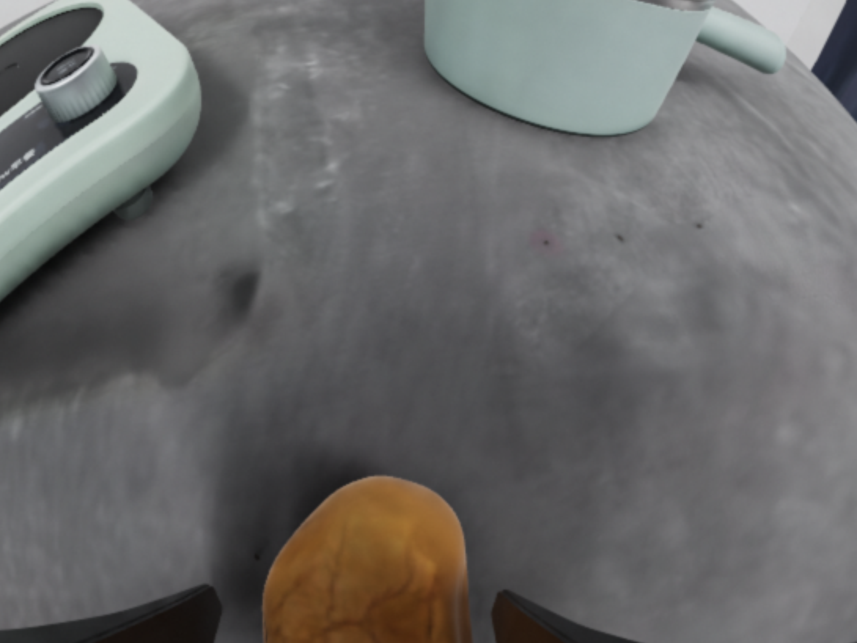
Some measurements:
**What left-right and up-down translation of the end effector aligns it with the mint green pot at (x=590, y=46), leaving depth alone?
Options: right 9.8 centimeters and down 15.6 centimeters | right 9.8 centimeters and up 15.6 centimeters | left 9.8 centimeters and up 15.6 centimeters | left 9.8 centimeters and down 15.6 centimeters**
right 9.8 centimeters and up 15.6 centimeters

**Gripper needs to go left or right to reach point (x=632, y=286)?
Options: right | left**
right

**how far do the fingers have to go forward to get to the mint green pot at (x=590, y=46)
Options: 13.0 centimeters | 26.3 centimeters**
13.0 centimeters

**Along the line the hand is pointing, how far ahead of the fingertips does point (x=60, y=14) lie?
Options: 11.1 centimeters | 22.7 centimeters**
22.7 centimeters

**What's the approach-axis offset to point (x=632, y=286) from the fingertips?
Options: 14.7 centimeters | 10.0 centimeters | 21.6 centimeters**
10.0 centimeters

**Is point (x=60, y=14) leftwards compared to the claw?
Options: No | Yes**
Yes

